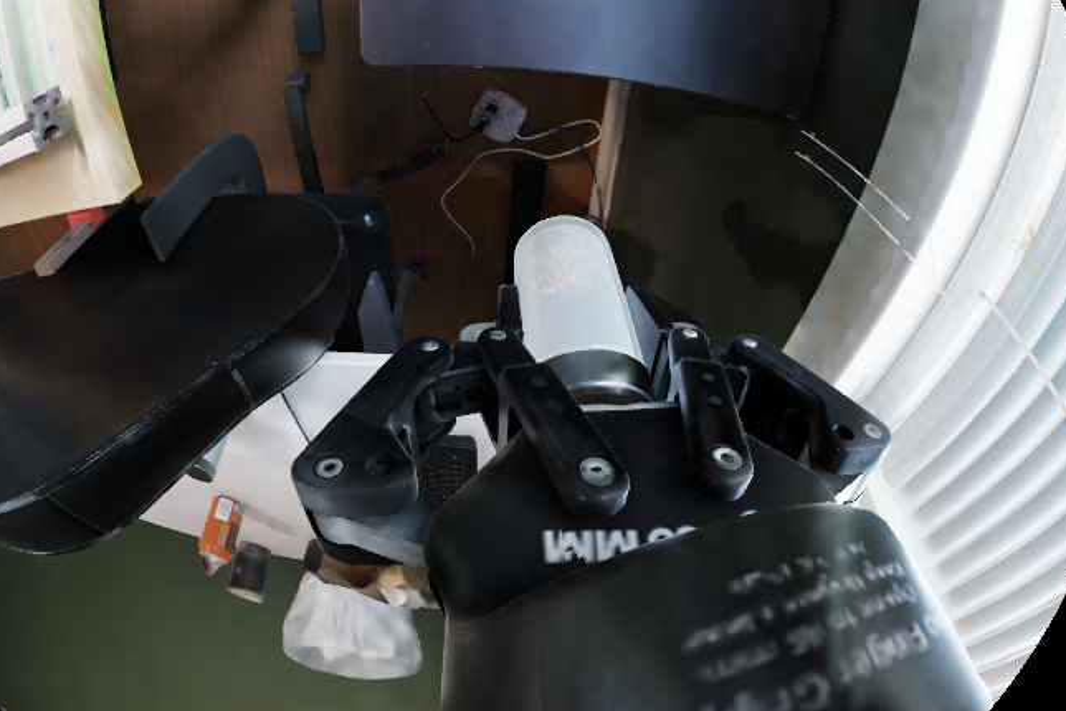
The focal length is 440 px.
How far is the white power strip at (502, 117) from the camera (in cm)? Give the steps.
Actual size: about 11.2 cm
Opposite edges: (475, 104), (520, 127)
Size in pixels = sqrt((520 - 475)^2 + (127 - 104)^2) = 51 px
Distance from the camera = focal length * actual size / size in pixels = 440 * 11.2 / 51 = 96.6 cm
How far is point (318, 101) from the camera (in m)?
0.91
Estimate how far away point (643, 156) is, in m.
0.77
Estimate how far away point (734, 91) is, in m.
0.30
